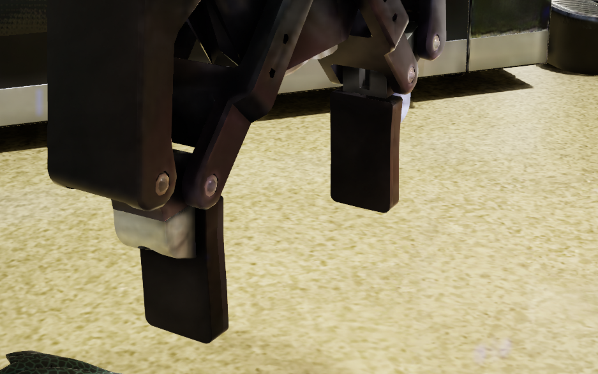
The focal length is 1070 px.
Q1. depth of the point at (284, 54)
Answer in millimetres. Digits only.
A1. 254

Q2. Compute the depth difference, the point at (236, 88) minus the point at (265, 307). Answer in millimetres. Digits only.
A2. -305

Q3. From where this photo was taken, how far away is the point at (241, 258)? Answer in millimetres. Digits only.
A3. 604

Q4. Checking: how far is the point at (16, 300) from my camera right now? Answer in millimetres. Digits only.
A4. 560

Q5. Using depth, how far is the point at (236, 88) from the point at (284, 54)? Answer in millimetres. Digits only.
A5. 16

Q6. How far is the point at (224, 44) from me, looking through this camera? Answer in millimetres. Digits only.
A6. 261

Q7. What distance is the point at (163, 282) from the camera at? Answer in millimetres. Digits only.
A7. 266

